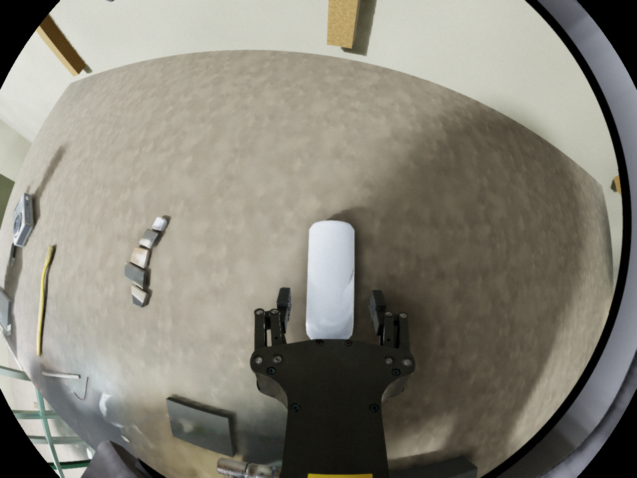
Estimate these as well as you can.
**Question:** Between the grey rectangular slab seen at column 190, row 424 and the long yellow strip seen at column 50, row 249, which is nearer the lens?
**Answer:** The grey rectangular slab

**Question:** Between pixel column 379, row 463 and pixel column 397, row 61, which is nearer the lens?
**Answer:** Pixel column 379, row 463

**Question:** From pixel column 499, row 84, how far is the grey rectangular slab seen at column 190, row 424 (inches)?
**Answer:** Roughly 25.9 inches

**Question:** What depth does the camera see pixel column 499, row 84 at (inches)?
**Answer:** Roughly 11.2 inches

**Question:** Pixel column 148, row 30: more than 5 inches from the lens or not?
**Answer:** Yes

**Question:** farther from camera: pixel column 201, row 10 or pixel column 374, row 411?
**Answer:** Pixel column 201, row 10

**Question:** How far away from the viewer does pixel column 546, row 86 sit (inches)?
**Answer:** Roughly 9.0 inches

